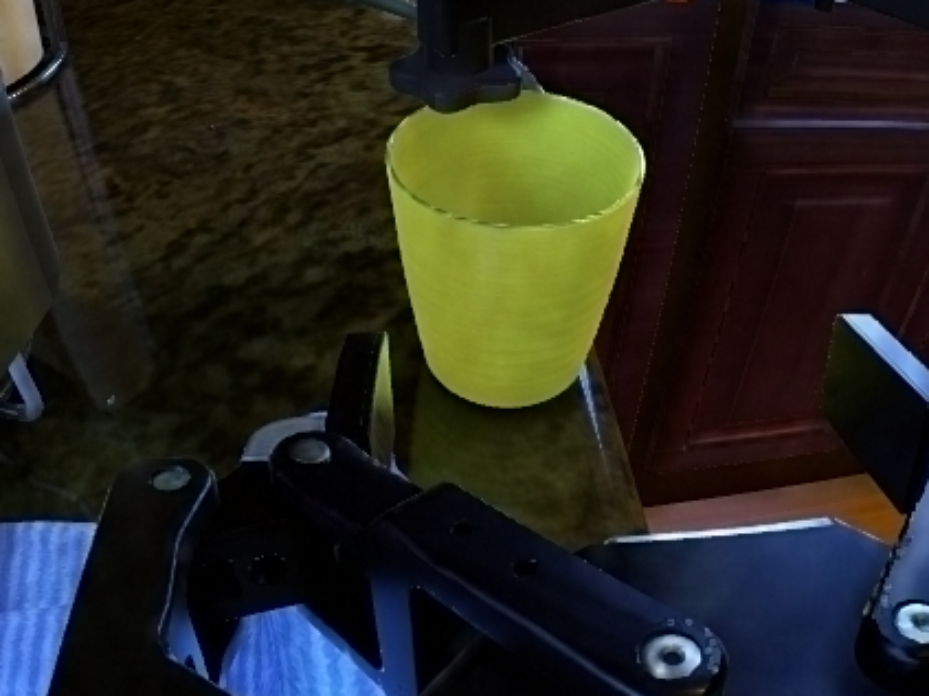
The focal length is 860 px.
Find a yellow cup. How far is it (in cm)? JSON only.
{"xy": [479, 214], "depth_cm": 30.1}
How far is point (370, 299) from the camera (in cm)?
32.5
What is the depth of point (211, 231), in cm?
35.4
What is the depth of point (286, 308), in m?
0.320
